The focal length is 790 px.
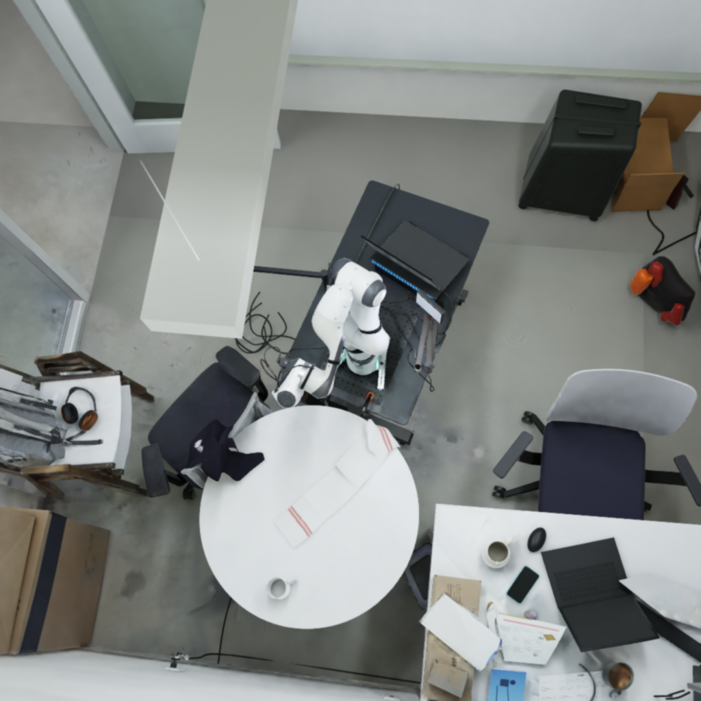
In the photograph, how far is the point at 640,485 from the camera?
3.45 metres

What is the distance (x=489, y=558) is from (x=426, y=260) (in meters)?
1.29

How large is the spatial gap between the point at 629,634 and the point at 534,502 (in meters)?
1.09

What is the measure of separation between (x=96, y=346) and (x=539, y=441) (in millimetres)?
2448

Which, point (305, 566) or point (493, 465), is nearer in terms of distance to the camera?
point (305, 566)

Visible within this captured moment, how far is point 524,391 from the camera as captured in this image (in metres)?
4.11

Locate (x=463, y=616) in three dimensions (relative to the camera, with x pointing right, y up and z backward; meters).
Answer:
(0.432, -1.015, -2.998)

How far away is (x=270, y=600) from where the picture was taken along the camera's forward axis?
315.3 cm

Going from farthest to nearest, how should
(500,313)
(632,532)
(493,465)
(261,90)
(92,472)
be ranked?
1. (500,313)
2. (493,465)
3. (92,472)
4. (632,532)
5. (261,90)

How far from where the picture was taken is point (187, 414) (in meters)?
3.71

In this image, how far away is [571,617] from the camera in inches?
118.21

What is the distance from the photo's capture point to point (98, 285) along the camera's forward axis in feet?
14.71

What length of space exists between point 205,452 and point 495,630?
1307 millimetres

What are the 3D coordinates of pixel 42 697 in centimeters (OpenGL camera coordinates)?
(-87.3, -98.1, -222.4)

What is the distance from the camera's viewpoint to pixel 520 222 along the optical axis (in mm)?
4426

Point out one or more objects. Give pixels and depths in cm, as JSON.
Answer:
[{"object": "suitcase", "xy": [588, 140], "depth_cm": 383.4}, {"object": "white towel", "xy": [348, 469], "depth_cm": 328.3}, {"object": "laptop", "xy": [584, 602], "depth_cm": 306.1}, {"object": "desk chair", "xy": [584, 434], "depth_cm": 353.3}]

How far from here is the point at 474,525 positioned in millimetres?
3195
